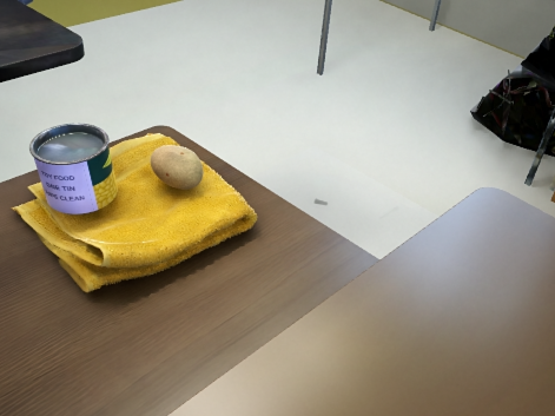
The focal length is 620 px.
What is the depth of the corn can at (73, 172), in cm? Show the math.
Physical span: about 8.6 cm
Endpoints: (65, 123), (81, 214)
Span in the image = sqrt((81 - 65)^2 + (214 - 123)^2) = 92 px
Depth = focal length * physical span / span in the image = 620 * 8.6 / 92 = 58.0 cm
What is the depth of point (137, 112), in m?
2.10
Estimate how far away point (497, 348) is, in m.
0.34
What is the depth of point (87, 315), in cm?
49.3
